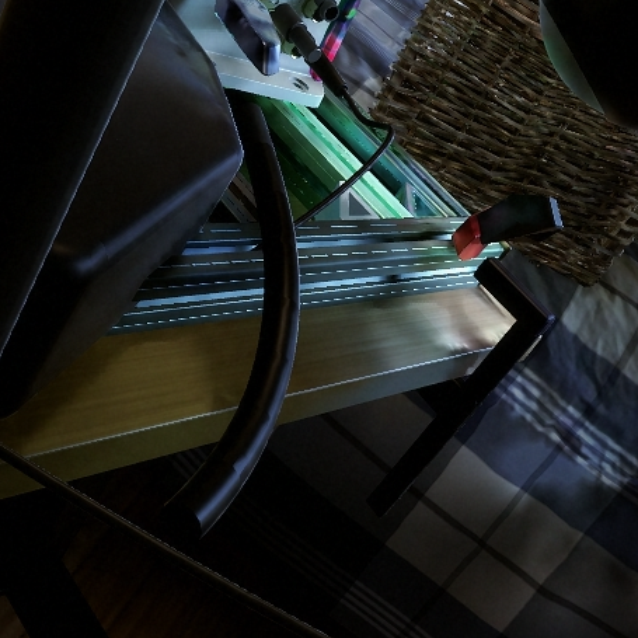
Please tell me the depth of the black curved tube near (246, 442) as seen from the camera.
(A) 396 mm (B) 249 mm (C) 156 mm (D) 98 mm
A
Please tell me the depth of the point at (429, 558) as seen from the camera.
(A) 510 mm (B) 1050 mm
B
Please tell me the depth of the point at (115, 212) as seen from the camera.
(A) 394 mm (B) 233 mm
A
